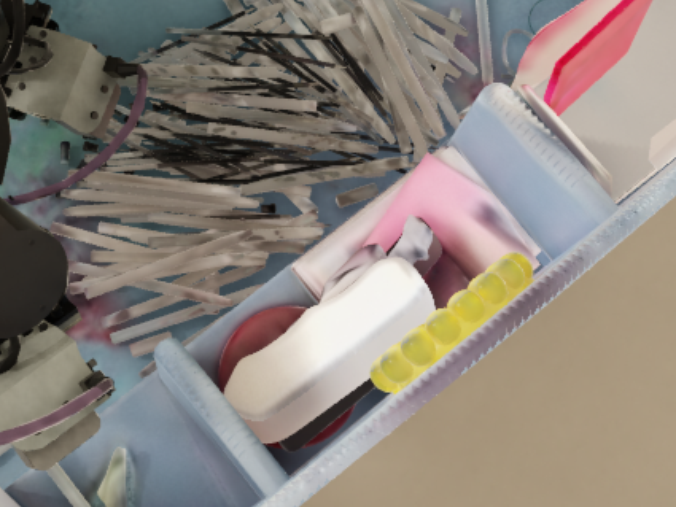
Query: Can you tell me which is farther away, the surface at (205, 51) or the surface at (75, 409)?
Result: The surface at (205, 51) is farther.
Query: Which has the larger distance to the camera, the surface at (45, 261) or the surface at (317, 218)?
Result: The more distant is the surface at (317, 218).
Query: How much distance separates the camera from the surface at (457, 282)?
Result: About 86.8cm.
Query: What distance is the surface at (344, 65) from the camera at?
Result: Depth: 103.9cm.
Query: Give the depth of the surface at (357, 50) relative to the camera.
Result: It's about 103.6cm away.
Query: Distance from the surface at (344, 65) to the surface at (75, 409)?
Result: The distance is about 47.0cm.
